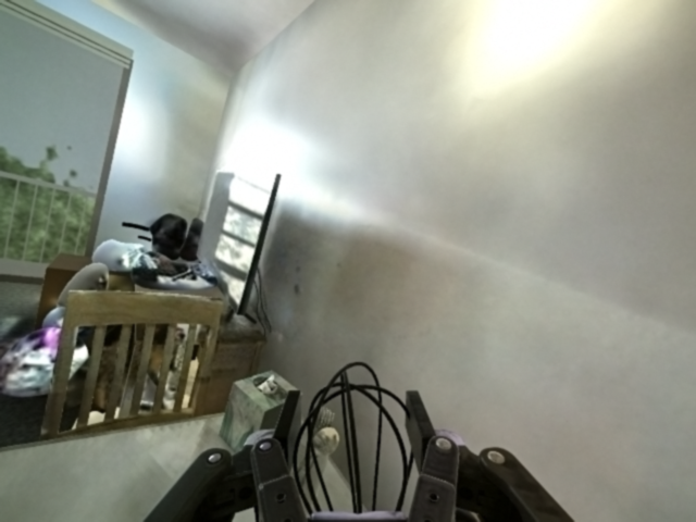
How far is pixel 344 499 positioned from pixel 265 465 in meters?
0.62

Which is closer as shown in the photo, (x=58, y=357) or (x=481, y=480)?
(x=481, y=480)

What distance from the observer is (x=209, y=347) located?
3.456 ft

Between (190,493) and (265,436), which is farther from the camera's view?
(265,436)

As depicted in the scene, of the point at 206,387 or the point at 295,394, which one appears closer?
the point at 295,394

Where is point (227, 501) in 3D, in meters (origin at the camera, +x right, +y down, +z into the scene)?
(-0.046, 0.092, 0.111)

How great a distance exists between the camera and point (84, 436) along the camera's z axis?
1.809 feet

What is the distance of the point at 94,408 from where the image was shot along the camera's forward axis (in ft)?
4.84

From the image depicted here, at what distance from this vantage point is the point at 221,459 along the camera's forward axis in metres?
0.11

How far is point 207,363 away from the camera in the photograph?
1.05m

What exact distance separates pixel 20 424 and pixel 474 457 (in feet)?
6.76

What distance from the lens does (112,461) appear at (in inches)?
20.54

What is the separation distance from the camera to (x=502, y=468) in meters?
0.11

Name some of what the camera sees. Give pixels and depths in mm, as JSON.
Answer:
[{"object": "wooden chair", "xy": [134, 303], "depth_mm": 907}, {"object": "spoon", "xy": [327, 436], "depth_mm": 524}, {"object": "black wire whisk", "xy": [358, 506], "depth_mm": 122}]

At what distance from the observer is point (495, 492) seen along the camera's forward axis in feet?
0.36

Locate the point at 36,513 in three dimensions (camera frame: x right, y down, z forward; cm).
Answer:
(-44.6, 36.2, 41.8)

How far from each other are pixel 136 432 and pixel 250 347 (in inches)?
26.68

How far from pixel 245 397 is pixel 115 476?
0.23 metres
